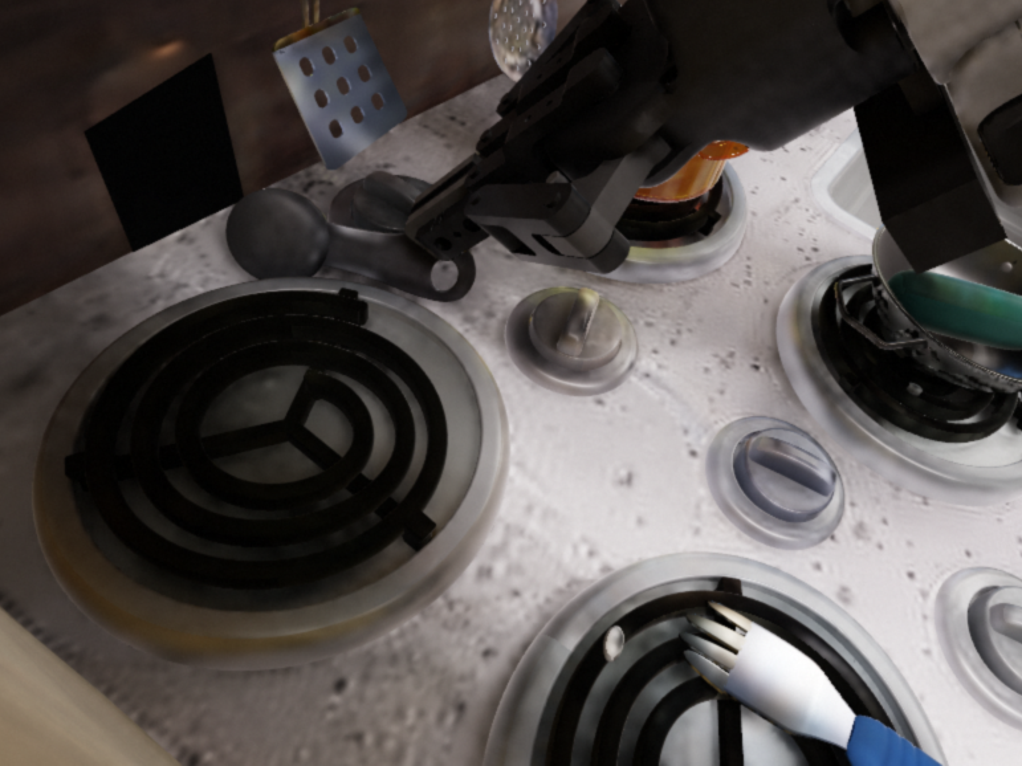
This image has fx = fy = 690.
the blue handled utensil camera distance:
18.7 centimetres.
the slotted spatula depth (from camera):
22.0 centimetres.
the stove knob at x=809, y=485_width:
3.6 centimetres.
